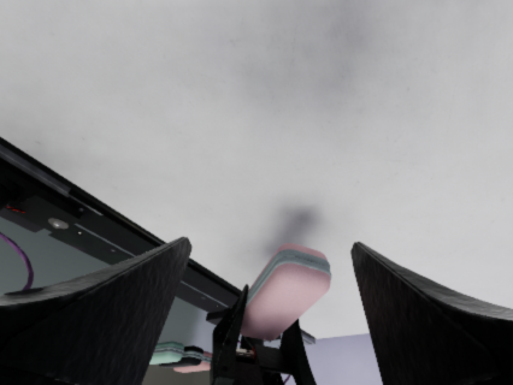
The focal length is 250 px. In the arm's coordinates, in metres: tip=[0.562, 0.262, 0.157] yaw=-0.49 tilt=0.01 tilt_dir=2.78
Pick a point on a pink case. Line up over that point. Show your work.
Pink case: pixel (266, 302)
Spot straight below the gripper: (281, 104)
Gap right in the image ≈ -0.010 m
Gap up in the image ≈ -0.189 m
Image right, in the arm's axes = (cos(yaw), sin(yaw)) = (cos(-0.49), sin(-0.49)) = (0.882, -0.471)
Image up, in the arm's axes = (-sin(yaw), cos(yaw)) = (0.471, 0.882)
Move = gap right · image right + gap up · image up = -0.010 · (0.882, -0.471) + (-0.189) · (0.471, 0.882) = (-0.098, -0.162) m
Goal = tip + move = (0.562, 0.262) + (-0.098, -0.162) = (0.464, 0.100) m
Distance to move = √((-0.098)² + (-0.162)²) = 0.189 m
Already lined up (within 0.02 m)? 0.189 ≥ 0.02, so no
